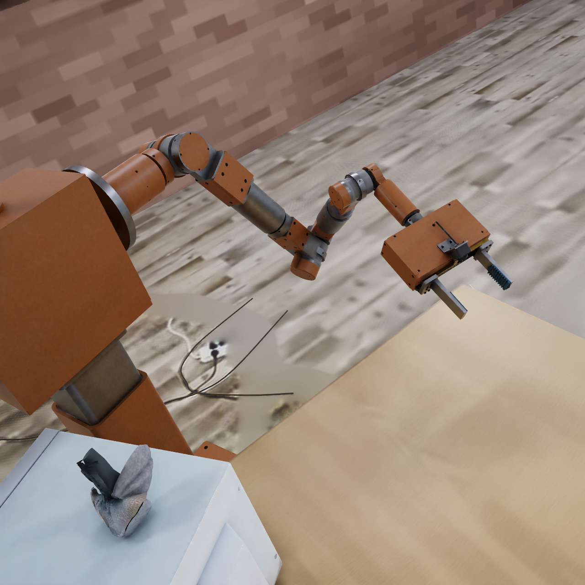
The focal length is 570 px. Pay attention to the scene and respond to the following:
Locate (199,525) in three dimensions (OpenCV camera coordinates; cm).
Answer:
(-10.2, 25.4, 61.6)

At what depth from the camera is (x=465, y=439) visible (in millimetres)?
921

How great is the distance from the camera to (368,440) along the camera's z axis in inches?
38.10

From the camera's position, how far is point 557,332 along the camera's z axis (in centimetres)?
104.9

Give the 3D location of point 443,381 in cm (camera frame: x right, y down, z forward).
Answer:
(27.3, 16.2, 102.7)

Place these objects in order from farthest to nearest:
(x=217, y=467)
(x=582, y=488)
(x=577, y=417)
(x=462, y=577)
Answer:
1. (x=577, y=417)
2. (x=582, y=488)
3. (x=462, y=577)
4. (x=217, y=467)

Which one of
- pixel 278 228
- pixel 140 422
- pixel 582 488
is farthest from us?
pixel 278 228

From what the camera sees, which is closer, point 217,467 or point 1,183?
point 217,467

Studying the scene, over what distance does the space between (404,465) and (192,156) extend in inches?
25.61

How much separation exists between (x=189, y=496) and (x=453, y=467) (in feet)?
1.457

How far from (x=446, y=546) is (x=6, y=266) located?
725 millimetres

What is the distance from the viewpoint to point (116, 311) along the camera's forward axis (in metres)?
0.939

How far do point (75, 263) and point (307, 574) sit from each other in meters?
0.573

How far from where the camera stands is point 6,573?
0.627m

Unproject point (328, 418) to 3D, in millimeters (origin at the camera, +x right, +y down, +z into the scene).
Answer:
(66, 229, 1027)

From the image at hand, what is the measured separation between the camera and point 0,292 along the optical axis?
2.546 ft

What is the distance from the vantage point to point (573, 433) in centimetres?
88.2

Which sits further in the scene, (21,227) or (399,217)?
(399,217)

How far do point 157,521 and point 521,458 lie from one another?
55.8cm

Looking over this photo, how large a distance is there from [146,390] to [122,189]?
0.362 m

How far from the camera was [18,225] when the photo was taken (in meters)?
0.780

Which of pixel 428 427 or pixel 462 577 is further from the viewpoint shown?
pixel 428 427

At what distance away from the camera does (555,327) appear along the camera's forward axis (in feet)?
3.480
